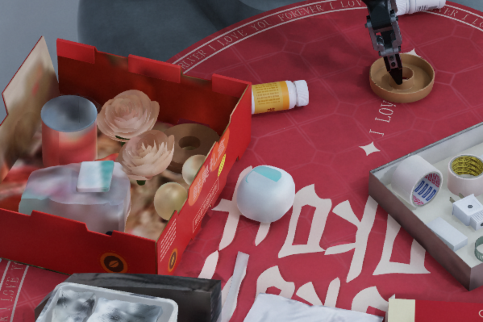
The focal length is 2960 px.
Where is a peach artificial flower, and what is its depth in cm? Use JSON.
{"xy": [143, 161], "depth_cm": 355.6}
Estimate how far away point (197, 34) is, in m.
4.106
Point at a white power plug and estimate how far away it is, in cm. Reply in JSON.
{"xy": [470, 214], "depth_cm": 355.2}
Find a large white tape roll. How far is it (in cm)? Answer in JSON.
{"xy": [423, 176], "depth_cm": 355.9}
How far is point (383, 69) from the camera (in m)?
3.801
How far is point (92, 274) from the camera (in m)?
3.346
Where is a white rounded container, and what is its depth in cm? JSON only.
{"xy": [266, 199], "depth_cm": 352.9}
